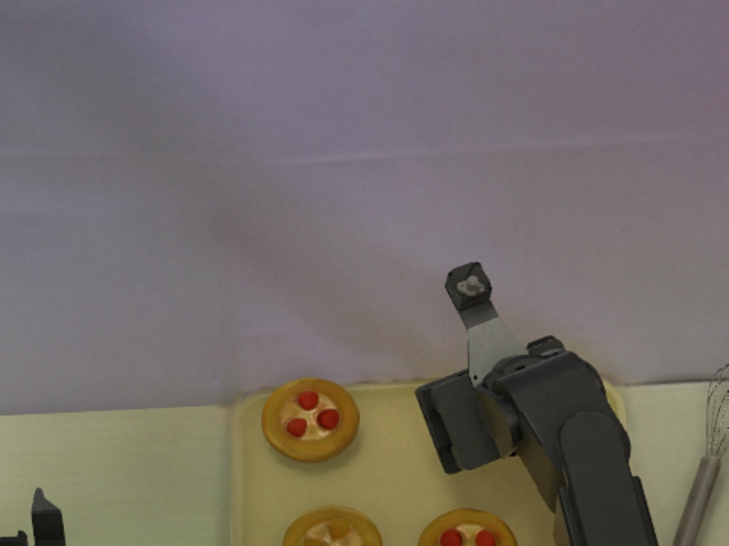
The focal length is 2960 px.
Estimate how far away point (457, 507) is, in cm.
218.6
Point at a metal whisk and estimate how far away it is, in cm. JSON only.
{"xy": [710, 472], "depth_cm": 217.1}
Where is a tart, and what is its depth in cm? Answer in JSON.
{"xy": [315, 416], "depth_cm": 221.5}
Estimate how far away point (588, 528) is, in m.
1.941
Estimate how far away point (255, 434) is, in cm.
223.7
